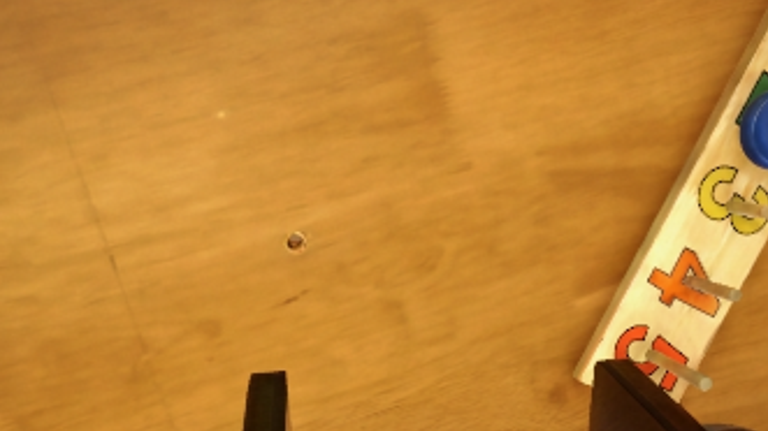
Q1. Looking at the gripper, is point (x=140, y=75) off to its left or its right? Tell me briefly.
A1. Horizontally, point (x=140, y=75) is offset from the gripper to the left.

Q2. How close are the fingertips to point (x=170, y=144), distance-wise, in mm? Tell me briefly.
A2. The distance separating point (x=170, y=144) from the fingertips is 230 mm.

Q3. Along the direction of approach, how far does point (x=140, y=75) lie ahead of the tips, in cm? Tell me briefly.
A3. The gripper's remaining advance to be level with point (x=140, y=75) is 21.8 cm.

